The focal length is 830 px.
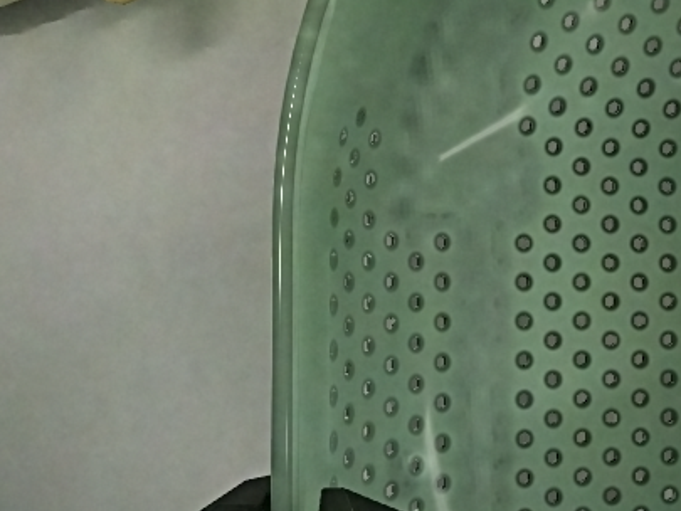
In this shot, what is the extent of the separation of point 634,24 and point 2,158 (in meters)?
0.182

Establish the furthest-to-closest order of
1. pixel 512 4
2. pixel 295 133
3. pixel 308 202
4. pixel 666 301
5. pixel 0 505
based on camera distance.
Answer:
pixel 666 301 > pixel 0 505 > pixel 512 4 > pixel 308 202 > pixel 295 133

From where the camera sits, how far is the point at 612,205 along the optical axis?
199 mm

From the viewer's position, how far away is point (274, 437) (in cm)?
9.7

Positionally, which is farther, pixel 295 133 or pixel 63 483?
pixel 63 483

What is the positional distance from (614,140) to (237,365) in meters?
0.129

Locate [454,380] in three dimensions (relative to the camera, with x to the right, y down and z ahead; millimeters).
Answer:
(26, 29, 191)

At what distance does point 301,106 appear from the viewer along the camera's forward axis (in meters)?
0.099

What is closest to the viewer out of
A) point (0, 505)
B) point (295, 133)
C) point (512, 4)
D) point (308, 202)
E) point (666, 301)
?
point (295, 133)

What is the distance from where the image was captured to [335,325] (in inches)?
6.63

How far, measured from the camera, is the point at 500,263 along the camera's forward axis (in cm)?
19.5

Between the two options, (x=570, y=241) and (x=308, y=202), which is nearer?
(x=308, y=202)

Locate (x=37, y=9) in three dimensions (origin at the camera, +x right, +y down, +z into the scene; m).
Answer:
(-0.093, -0.076, 0.255)

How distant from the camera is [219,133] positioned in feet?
0.851

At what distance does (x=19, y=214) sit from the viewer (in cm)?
25.2

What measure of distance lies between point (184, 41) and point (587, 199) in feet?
0.442

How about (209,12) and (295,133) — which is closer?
(295,133)

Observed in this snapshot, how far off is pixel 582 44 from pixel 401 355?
82mm

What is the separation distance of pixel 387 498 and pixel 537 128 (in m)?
0.091

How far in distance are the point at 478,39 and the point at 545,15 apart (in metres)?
0.017

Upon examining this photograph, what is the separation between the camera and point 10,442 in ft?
0.818

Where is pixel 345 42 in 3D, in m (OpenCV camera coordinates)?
(0.001, -0.036, 0.139)

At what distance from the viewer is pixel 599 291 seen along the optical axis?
198mm
